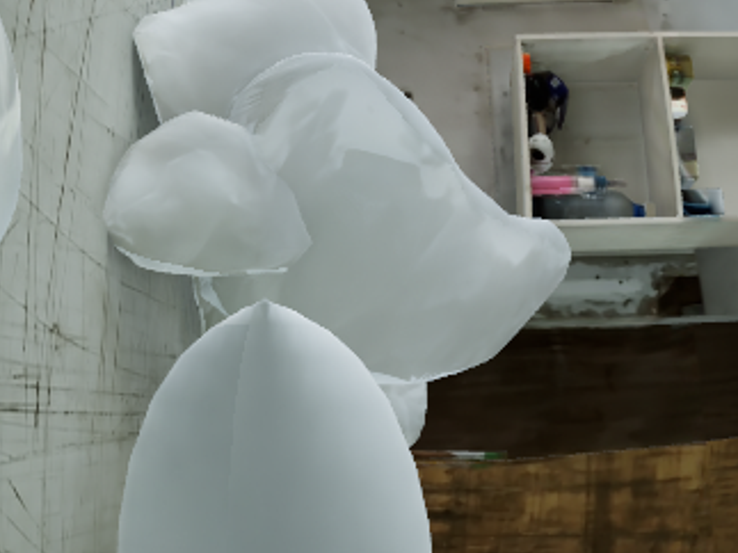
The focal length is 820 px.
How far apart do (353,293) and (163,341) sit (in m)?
0.225

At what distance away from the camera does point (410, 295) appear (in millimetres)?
958

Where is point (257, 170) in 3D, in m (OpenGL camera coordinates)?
(-0.106, 0.101, -0.773)

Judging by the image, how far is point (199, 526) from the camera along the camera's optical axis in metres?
0.131

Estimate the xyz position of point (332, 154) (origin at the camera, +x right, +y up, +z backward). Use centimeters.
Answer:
(-3.5, 12.0, -80.1)

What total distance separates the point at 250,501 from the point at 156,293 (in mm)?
710

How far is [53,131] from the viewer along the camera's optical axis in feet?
1.938

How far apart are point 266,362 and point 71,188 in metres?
0.546

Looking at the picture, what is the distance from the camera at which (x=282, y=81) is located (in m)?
0.751

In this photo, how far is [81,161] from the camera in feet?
2.098

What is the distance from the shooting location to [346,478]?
0.135 m

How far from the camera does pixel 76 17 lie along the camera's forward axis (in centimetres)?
62.1

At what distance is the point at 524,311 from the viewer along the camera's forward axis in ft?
3.320

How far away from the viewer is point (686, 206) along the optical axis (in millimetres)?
1886

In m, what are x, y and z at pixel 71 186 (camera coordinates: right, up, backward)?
(-0.236, 0.071, -0.624)
